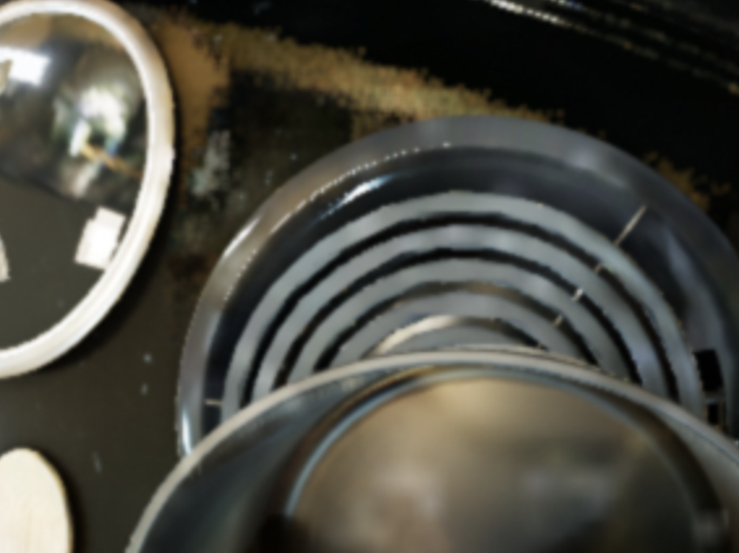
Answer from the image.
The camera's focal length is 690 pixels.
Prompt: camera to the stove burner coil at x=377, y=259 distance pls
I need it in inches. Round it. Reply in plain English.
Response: It's 10in away.

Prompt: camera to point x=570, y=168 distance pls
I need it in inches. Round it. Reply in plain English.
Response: It's 9in away.

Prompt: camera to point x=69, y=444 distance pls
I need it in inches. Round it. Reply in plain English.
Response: It's 11in away.

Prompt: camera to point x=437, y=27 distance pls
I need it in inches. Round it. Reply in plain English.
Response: It's 10in away.

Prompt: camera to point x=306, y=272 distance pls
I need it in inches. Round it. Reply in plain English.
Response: It's 10in away.

